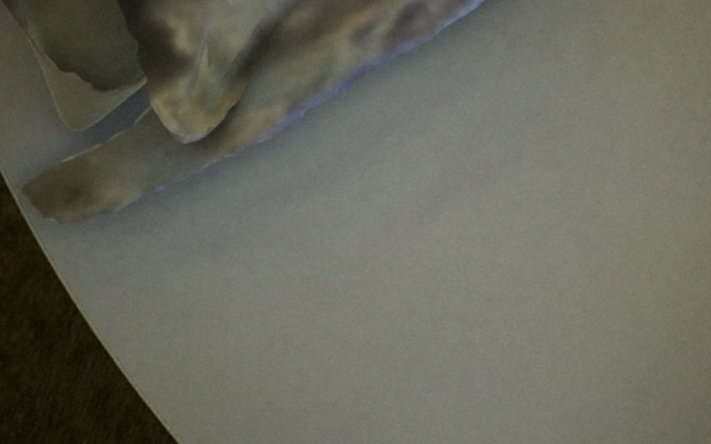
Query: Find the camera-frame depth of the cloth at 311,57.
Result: Around 289 millimetres.
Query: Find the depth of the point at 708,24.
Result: Around 311 millimetres.
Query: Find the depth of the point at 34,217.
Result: Around 359 millimetres.
